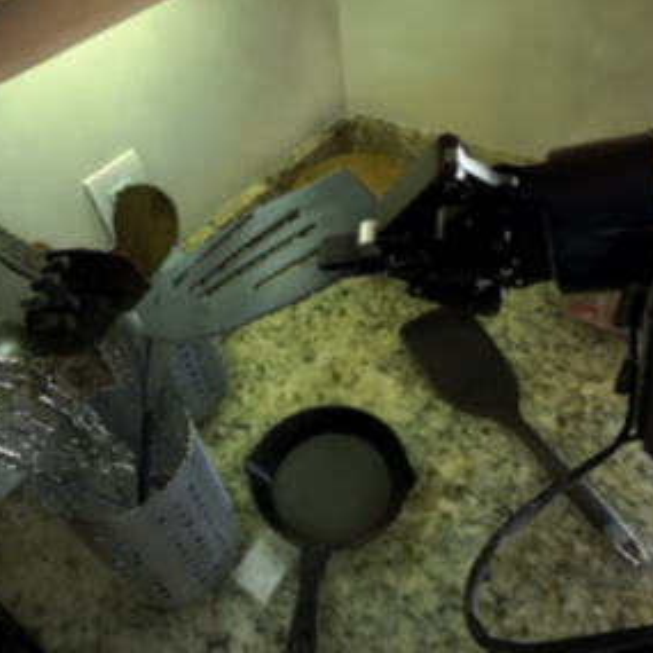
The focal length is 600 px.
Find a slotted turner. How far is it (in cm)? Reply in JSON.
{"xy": [234, 310], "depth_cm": 36.5}
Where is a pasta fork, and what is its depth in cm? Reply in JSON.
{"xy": [67, 331], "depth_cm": 47.4}
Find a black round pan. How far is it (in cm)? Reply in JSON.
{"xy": [347, 459], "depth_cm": 62.4}
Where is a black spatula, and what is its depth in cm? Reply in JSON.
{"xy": [491, 383], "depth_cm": 67.1}
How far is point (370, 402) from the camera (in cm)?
67.6
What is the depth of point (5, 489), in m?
0.641
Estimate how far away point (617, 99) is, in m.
0.680
